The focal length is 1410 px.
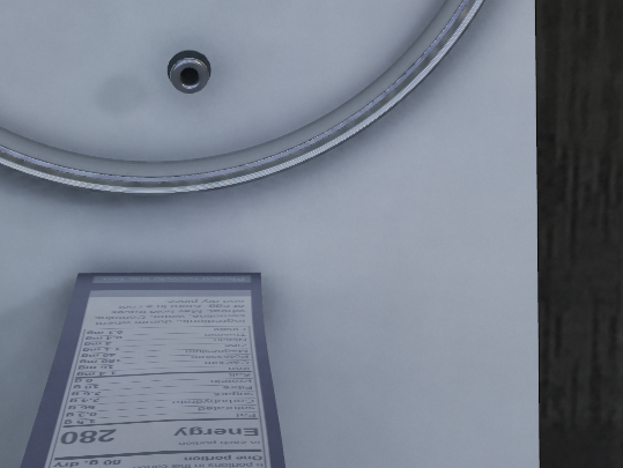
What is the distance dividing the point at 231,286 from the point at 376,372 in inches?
1.76

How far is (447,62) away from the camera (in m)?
0.33

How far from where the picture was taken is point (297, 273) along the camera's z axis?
33.5 cm

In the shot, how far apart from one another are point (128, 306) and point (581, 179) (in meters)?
0.71

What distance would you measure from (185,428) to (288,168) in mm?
92

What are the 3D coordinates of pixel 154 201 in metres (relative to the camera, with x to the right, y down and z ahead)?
(-0.037, -0.008, 0.329)

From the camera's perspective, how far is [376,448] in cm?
34.8

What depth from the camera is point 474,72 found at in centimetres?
32.5

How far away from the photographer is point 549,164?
0.97 metres

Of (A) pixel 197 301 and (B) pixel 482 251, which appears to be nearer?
(A) pixel 197 301

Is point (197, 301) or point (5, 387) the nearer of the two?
point (197, 301)

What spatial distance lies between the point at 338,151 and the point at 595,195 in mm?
679

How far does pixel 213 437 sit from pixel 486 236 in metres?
0.12

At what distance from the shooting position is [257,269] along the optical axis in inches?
13.16

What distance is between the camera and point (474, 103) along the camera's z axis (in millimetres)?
327

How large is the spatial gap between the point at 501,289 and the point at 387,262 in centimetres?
2.8

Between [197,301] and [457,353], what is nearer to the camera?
[197,301]

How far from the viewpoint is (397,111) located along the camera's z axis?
0.33m

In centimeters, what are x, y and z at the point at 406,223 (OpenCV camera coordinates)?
(2.2, -0.2, 33.4)

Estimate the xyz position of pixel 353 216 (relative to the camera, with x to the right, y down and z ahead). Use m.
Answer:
(0.010, -0.004, 0.332)

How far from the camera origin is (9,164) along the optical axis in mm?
311
